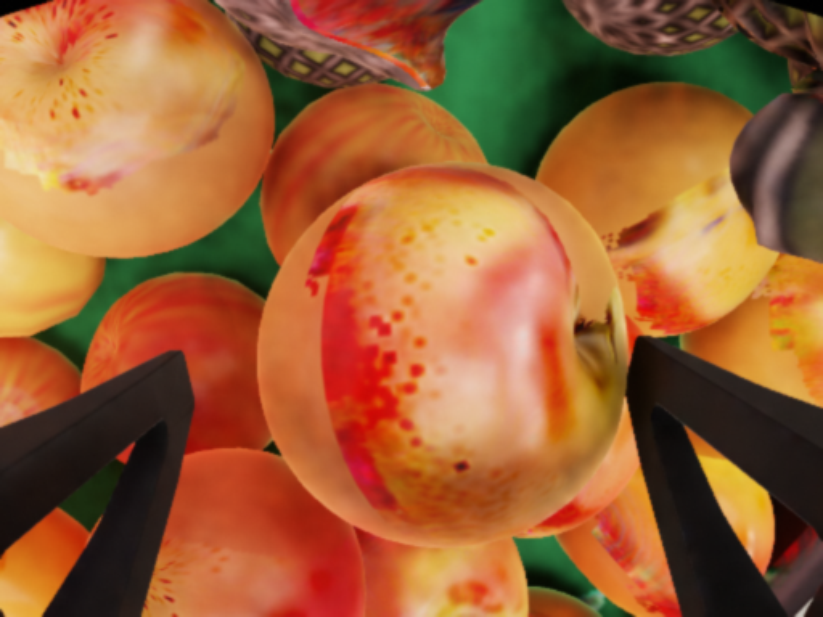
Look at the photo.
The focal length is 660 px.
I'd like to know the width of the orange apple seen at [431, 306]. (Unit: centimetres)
About 7.2 cm, judging by the image.
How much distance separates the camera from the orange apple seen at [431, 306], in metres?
Roughly 0.105 m from the viewpoint.
